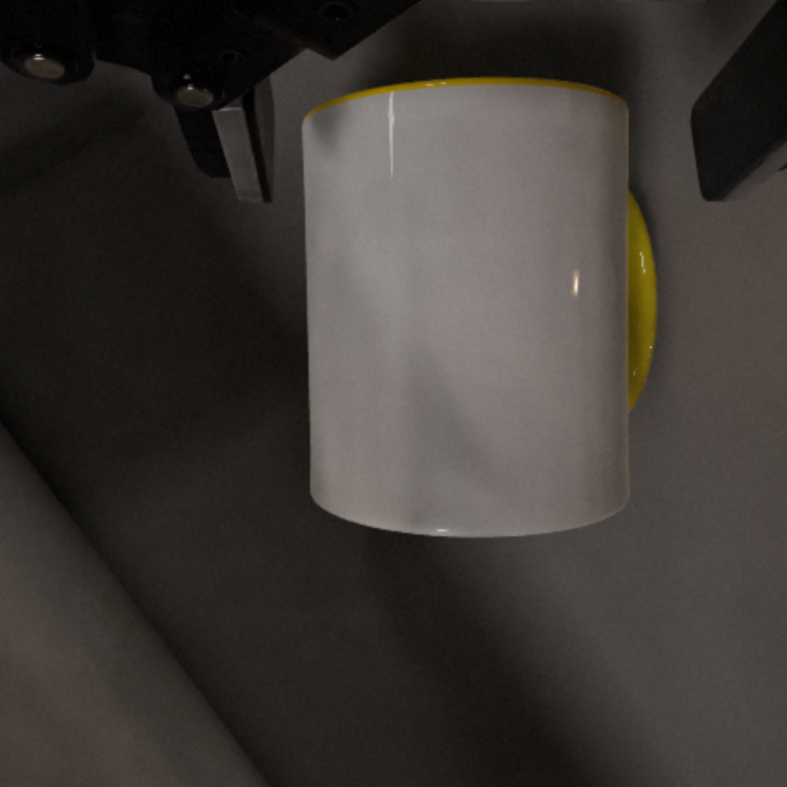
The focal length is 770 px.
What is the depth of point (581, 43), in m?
0.249
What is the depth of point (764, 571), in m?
0.272
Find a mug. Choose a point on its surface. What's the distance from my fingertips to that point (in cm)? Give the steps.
Where the fingertips would meet: at (474, 185), depth: about 16.7 cm
Mug: at (452, 268), depth: about 16.1 cm
Forward = object depth - fingertip depth = 16.1 - 16.7 = -0.6 cm
Right of the fingertips: about -0.5 cm
Down from the fingertips: about 1.8 cm
Distance = sqrt(forward^2 + right^2 + down^2) = sqrt((-0.6)^2 + (-0.5)^2 + 1.8^2) = 2.0 cm
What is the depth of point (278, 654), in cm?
23.7
